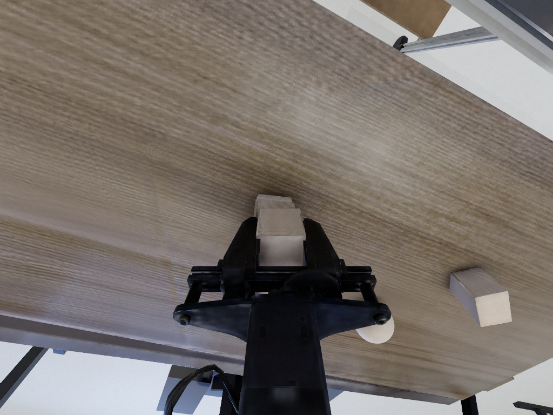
Q: What's the z-distance of point [412, 84] from the camera?
A) 0.225m
B) 0.145m
C) 0.538m
D) 0.348m
A: B
Q: Let me check the distance from point [120, 334] to the block at [490, 312].
A) 0.154m
B) 0.092m
C) 0.257m
D) 0.431m
A: D
Q: What is the depth value of the block at [490, 312]?
A) 0.433m
B) 0.214m
A: B
Q: Straight-line distance, point [382, 330] to point [181, 37]?
A) 0.303m
B) 1.185m
C) 0.599m
A: A
Q: Say the depth of point [296, 388].
A) 0.071m
B) 0.043m
C) 0.117m
D) 0.026m
A: A
Q: Point [451, 214] is how far from point [412, 84]?
A) 0.202m
B) 0.125m
A: B
Q: 0.067m: is point [181, 37] farther than that from the camera?
A) Yes
B) No
A: A
Q: Seen from the camera, which is farther off, point [403, 220] or point [120, 334]?
A) point [120, 334]
B) point [403, 220]
A: A
